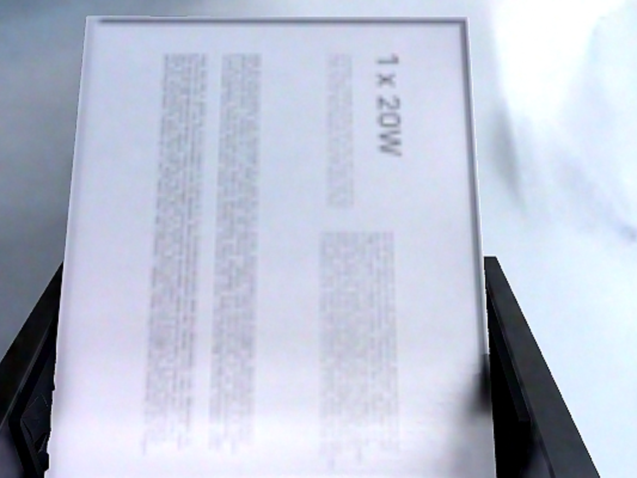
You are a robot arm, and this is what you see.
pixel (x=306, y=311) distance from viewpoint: 12.4 cm
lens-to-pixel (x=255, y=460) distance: 11.8 cm
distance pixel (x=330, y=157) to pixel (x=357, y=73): 1.9 cm
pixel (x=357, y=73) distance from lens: 13.6 cm
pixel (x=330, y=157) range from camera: 13.2 cm
